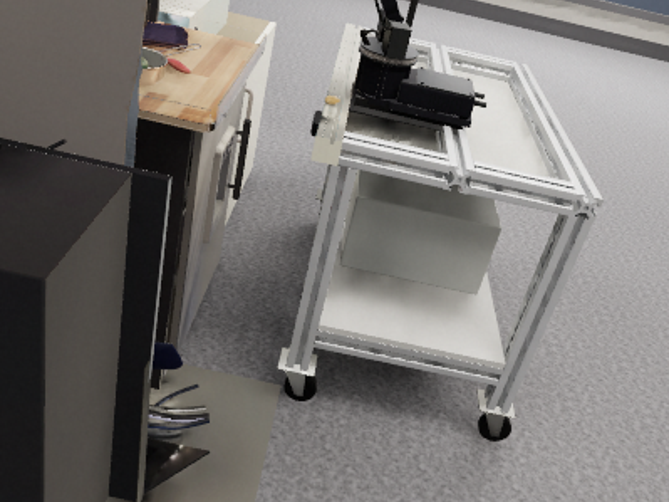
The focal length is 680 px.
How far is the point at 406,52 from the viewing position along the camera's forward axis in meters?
1.036

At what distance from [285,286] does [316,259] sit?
449 millimetres

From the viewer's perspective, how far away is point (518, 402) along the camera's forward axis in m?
1.331

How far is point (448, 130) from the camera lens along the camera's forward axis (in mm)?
1047

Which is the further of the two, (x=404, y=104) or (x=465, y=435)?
(x=465, y=435)

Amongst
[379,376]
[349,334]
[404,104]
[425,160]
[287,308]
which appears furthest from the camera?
[287,308]

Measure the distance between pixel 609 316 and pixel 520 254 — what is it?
10.76 inches

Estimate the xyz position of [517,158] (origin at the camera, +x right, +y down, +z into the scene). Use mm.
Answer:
(304, -154, 1108)

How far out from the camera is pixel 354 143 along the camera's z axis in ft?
3.062

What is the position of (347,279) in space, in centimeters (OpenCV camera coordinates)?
(2.5, 4.9, 122.7)

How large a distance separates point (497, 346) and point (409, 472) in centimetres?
24.9

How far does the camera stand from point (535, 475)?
3.908ft

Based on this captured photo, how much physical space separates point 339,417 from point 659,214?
150.0 centimetres

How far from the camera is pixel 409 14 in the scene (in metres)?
1.158

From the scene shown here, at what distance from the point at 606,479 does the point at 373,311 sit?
0.504m

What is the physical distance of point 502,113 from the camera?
1.282 metres

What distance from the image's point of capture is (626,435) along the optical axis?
51.79 inches

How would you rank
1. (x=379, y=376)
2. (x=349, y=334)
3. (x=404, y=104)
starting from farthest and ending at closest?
(x=379, y=376)
(x=349, y=334)
(x=404, y=104)

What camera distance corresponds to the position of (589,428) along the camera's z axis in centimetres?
131.0

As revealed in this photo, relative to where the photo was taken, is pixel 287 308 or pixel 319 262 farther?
pixel 287 308

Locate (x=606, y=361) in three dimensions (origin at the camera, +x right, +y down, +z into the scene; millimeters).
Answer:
(590, 237, 1490)

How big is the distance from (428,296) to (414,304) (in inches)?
1.66

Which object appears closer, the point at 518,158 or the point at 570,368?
the point at 518,158
